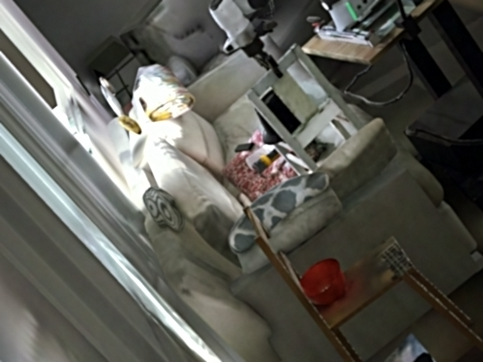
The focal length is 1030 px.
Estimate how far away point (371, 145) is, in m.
3.516
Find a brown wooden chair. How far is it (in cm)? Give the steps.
Position in the image: (373, 280)
Opposite edges: (316, 323), (399, 245)
Size in the image = √((399 - 316)² + (323 - 245)²) = 114 px
Actual size ≈ 38.1 cm
Distance = focal length × actual size / size in the image = 1030 × 38.1 / 114 = 344.2 cm
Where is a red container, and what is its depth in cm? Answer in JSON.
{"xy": [324, 291], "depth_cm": 327.4}
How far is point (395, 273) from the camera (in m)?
3.247
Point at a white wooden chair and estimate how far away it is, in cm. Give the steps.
Position in the image: (324, 100)
Opposite edges: (275, 130), (331, 85)
Size in the image = √((331 - 275)² + (130 - 85)²) = 72 px
Actual size ≈ 26.5 cm
Distance = focal length × actual size / size in the image = 1030 × 26.5 / 72 = 379.1 cm
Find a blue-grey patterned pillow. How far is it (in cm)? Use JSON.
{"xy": [309, 196], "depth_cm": 342.6}
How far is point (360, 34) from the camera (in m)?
3.883
